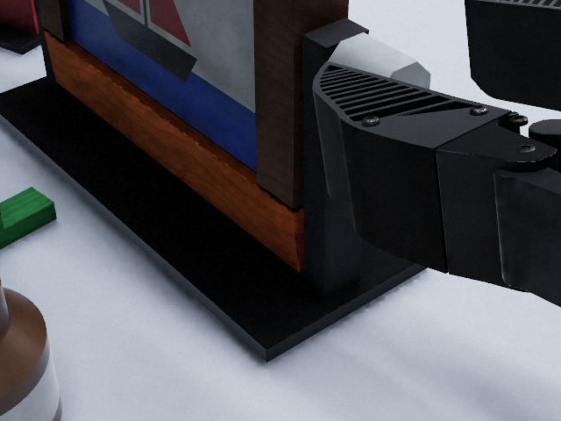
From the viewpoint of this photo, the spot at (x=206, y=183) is 36.2 cm away.
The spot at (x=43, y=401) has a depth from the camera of 28.9 cm.
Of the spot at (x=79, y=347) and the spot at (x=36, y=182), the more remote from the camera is the spot at (x=36, y=182).
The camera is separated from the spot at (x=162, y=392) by 31.3 cm.
